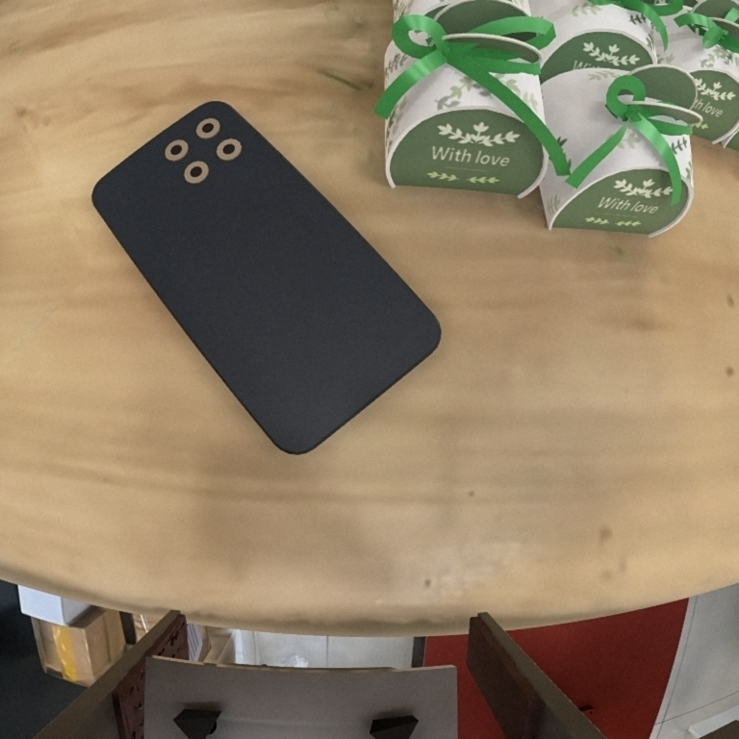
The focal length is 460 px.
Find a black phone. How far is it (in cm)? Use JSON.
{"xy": [313, 300], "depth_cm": 19.4}
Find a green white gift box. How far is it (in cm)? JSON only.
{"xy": [438, 76], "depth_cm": 14.9}
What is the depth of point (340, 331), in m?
0.193
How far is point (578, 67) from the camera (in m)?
0.183
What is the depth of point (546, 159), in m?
0.172
